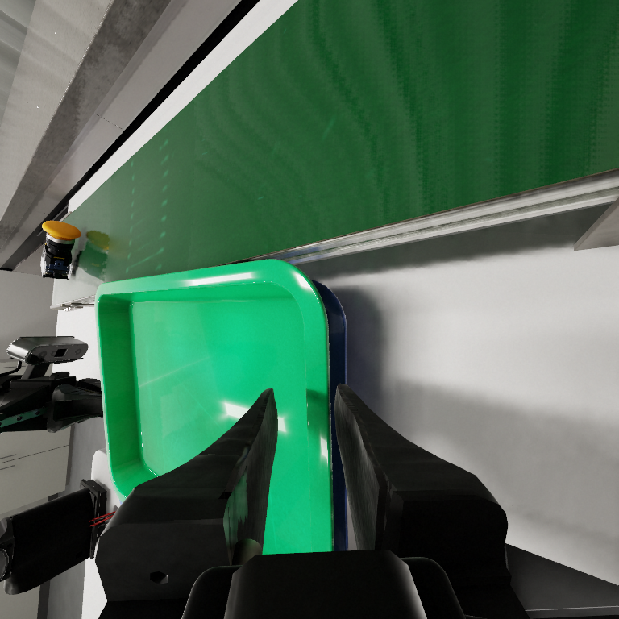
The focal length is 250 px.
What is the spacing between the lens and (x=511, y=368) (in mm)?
132

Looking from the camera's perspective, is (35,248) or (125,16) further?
(35,248)

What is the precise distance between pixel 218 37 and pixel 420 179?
0.422 meters

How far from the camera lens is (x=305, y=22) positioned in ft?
0.461

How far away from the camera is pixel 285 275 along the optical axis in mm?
128

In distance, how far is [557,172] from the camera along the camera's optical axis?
0.075 meters

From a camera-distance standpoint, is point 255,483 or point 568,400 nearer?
point 255,483

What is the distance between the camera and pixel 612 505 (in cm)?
10.9

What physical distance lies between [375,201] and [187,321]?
20.4 cm

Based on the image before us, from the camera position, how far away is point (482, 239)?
0.472 ft

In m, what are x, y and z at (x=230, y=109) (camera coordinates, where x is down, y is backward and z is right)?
(-0.140, -0.176, -0.055)

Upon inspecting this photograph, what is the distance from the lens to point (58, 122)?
0.433m

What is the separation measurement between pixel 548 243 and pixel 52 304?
62.8 cm

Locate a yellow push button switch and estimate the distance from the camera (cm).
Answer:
(56, 245), 33.8 cm

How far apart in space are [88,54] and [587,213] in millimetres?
547

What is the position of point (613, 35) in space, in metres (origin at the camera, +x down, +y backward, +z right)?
(-0.078, -0.072, 0.086)

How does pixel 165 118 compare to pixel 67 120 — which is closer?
pixel 165 118

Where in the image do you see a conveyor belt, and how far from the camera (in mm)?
(529, 206), 91 mm

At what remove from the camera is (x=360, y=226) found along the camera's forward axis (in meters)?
0.110
